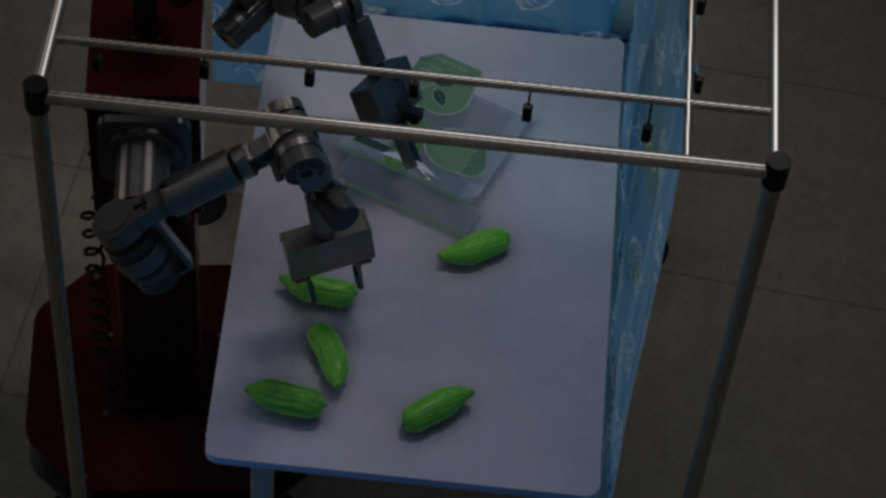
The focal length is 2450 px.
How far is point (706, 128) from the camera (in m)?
5.471
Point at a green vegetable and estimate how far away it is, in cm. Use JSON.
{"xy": [482, 250], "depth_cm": 423.4}
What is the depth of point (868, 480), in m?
4.926
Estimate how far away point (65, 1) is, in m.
3.231
